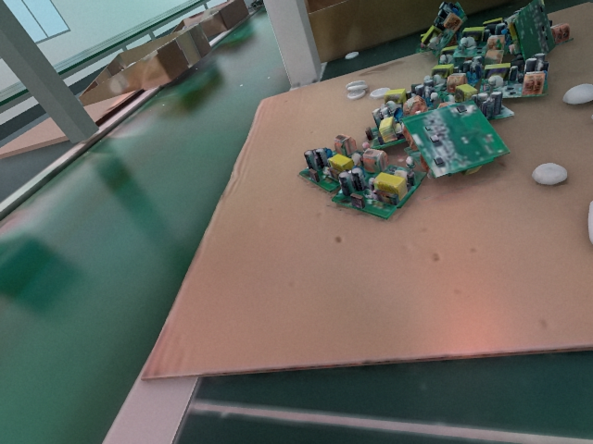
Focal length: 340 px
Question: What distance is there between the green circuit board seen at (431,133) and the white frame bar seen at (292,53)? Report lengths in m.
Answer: 0.282 m

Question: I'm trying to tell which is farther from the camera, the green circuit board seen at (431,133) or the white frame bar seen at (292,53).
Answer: The white frame bar

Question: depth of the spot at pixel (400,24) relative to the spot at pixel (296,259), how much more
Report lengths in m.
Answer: 0.261 m

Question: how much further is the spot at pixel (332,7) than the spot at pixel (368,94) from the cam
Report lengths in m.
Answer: 0.092 m

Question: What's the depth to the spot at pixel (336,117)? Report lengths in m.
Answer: 0.342 m

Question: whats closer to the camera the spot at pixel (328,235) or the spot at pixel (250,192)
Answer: The spot at pixel (328,235)

